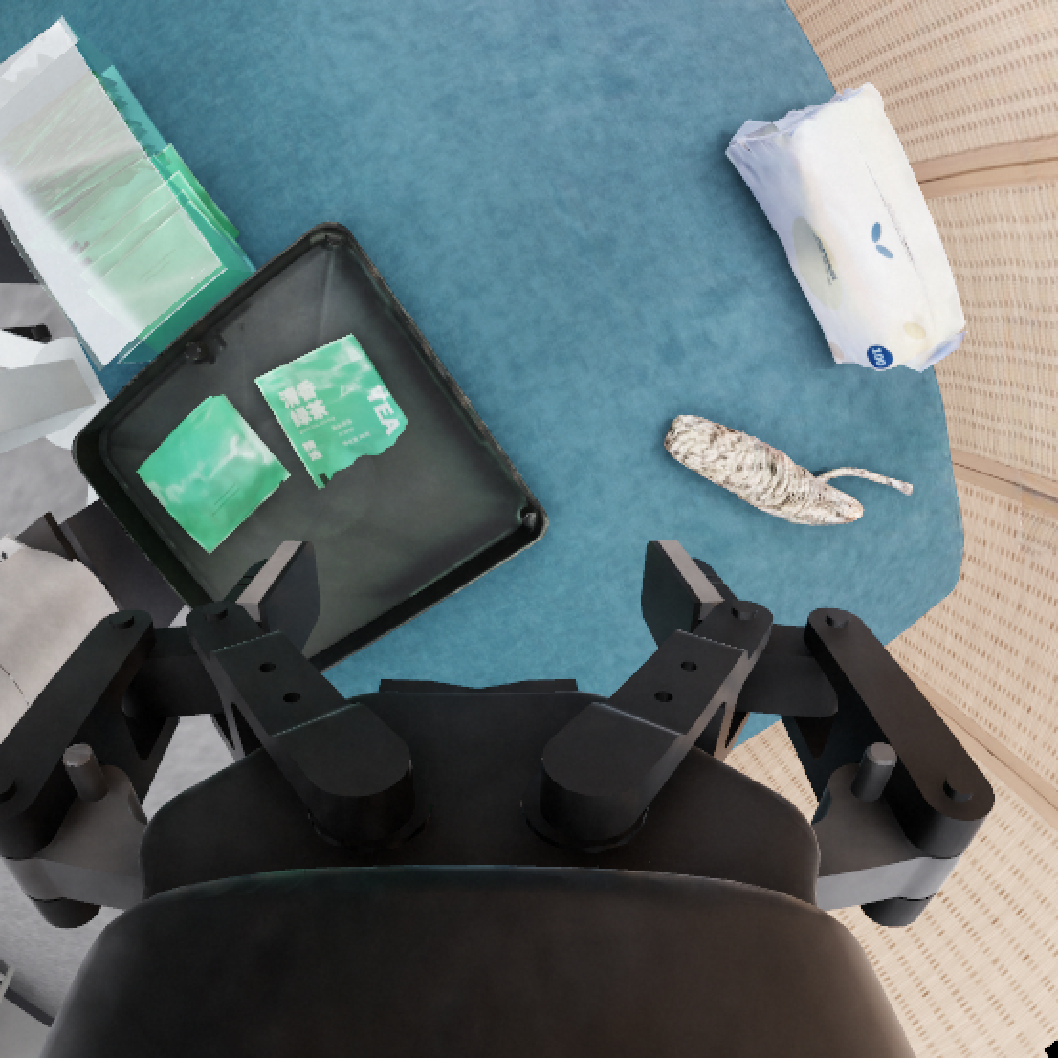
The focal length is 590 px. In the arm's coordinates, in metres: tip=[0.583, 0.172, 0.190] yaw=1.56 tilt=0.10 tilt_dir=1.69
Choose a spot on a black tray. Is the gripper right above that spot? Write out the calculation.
Black tray: at (410, 517)
Spot straight below the gripper: (443, 406)
Offset right in the picture ≈ -0.027 m
Offset up in the picture ≈ -0.085 m
Picture right, in the arm's axes = (cos(yaw), sin(yaw)) = (cos(1.56), sin(1.56)) = (0.011, 1.000)
Picture up, in the arm's axes = (-sin(yaw), cos(yaw)) = (-1.000, 0.011)
Move = offset right * picture right + offset up * picture up = -0.027 * (0.011, 1.000) + (-0.085) * (-1.000, 0.011) = (0.085, -0.028) m
New position = tip + move = (0.583, 0.172) + (0.085, -0.028) = (0.668, 0.144) m
Length of the move = sqrt(0.085^2 + (-0.028)^2) = 0.089 m
Lined up (within 0.02 m)? 0.089 >= 0.02, so no
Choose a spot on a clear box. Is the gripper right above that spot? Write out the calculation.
Clear box: at (113, 293)
Spot straight below the gripper: (443, 406)
Offset right in the picture ≈ -0.203 m
Offset up in the picture ≈ 0.092 m
Picture right, in the arm's axes = (cos(yaw), sin(yaw)) = (cos(1.56), sin(1.56)) = (0.011, 1.000)
Picture up, in the arm's axes = (-sin(yaw), cos(yaw)) = (-1.000, 0.011)
Move = offset right * picture right + offset up * picture up = -0.203 * (0.011, 1.000) + 0.092 * (-1.000, 0.011) = (-0.094, -0.202) m
New position = tip + move = (0.583, 0.172) + (-0.094, -0.202) = (0.489, -0.030) m
Length of the move = sqrt((-0.094)^2 + (-0.202)^2) = 0.223 m
Lined up (within 0.02 m)? 0.223 >= 0.02, so no
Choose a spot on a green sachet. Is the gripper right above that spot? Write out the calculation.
Green sachet: at (339, 398)
Spot straight below the gripper: (443, 406)
Offset right in the picture ≈ -0.075 m
Offset up in the picture ≈ 0.009 m
Picture right, in the arm's axes = (cos(yaw), sin(yaw)) = (cos(1.56), sin(1.56)) = (0.011, 1.000)
Picture up, in the arm's axes = (-sin(yaw), cos(yaw)) = (-1.000, 0.011)
Move = offset right * picture right + offset up * picture up = -0.075 * (0.011, 1.000) + 0.009 * (-1.000, 0.011) = (-0.010, -0.075) m
New position = tip + move = (0.583, 0.172) + (-0.010, -0.075) = (0.573, 0.097) m
Length of the move = sqrt((-0.010)^2 + (-0.075)^2) = 0.076 m
Lined up (within 0.02 m)? 0.076 >= 0.02, so no
